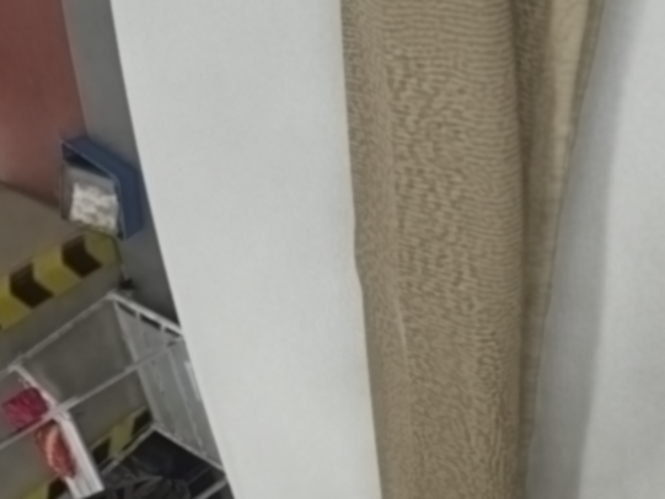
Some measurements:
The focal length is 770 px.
Input: i need the depth for the rack at column 160, row 352
Output: 196 cm
Input: Is the blue bin at column 127, row 183 less than 100 cm from the camera? Write 1 for yes and 0 for no.
Output: 0
Input: The surface at column 596, row 290 from the rack at column 160, row 352, distance?
Output: 182 cm
Input: depth from camera for the surface at column 518, row 62
Output: 21 cm
